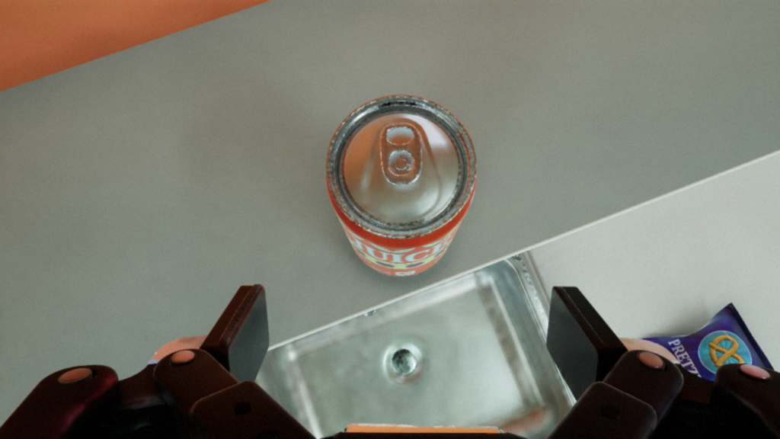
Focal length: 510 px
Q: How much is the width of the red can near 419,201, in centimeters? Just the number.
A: 5.5
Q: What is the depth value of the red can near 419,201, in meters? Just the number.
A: 0.181
